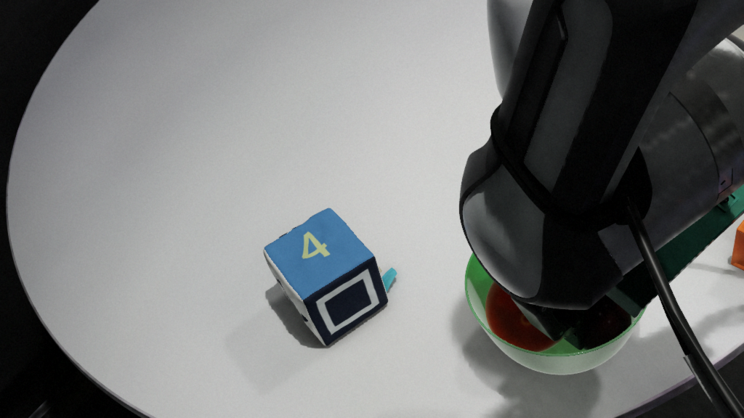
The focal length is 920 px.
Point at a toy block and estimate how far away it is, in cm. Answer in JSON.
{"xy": [330, 297], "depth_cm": 82.1}
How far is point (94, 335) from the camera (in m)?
0.929
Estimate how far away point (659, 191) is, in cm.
45.2
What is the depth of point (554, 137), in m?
0.391
